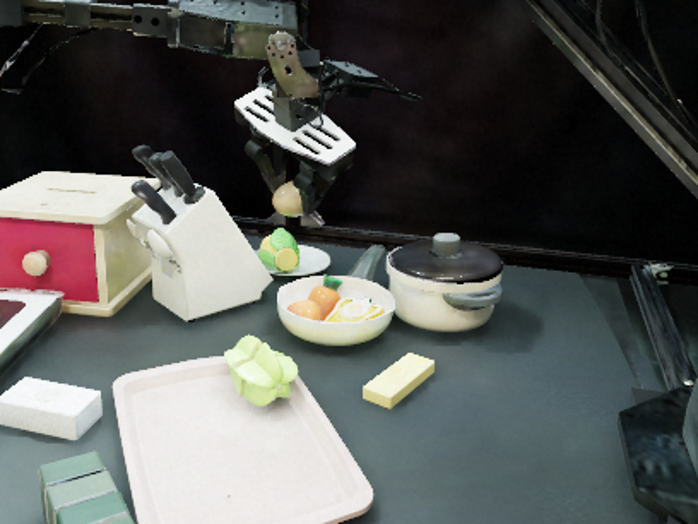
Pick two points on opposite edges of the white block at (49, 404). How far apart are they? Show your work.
Physical span ≈ 4.2 cm
Edge pixels: (44, 432), (54, 382)
Apparent span = √((54 − 44)² + (432 − 382)²) = 51 px
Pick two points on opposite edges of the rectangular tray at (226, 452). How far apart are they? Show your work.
Physical span ≈ 15.1 cm
Edge pixels: (126, 473), (336, 431)
Apparent span = √((336 − 126)² + (473 − 431)²) = 214 px
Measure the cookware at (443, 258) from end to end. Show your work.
Physical span ≈ 11.1 cm
Edge pixels: (390, 258), (500, 258)
Apparent span = 500 − 390 = 110 px
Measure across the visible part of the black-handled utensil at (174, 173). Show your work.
Physical span ≈ 5.7 cm
Edge pixels: (160, 157), (198, 200)
Apparent span = √((198 − 160)² + (200 − 157)²) = 57 px
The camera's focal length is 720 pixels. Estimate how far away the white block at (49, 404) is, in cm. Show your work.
Distance = focal length × physical span ÷ apparent span = 720 × 4.2 ÷ 51 = 59.3 cm
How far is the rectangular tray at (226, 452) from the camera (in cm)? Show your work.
Distance = focal length × physical span ÷ apparent span = 720 × 15.1 ÷ 214 = 50.8 cm
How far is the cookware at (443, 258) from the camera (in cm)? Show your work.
Distance = focal length × physical span ÷ apparent span = 720 × 11.1 ÷ 110 = 72.7 cm
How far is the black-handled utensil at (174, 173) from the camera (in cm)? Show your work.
Distance = focal length × physical span ÷ apparent span = 720 × 5.7 ÷ 57 = 72.0 cm
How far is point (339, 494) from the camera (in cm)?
48.5
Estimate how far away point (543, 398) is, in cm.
60.9
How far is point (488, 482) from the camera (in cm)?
50.4
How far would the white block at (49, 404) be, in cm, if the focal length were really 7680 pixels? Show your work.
Distance = focal length × physical span ÷ apparent span = 7680 × 4.2 ÷ 51 = 632.5 cm
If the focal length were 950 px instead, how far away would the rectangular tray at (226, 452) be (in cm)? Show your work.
Distance = focal length × physical span ÷ apparent span = 950 × 15.1 ÷ 214 = 67.0 cm
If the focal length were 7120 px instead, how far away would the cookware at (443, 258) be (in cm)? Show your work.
Distance = focal length × physical span ÷ apparent span = 7120 × 11.1 ÷ 110 = 718.5 cm
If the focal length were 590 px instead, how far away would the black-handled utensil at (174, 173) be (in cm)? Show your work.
Distance = focal length × physical span ÷ apparent span = 590 × 5.7 ÷ 57 = 59.0 cm
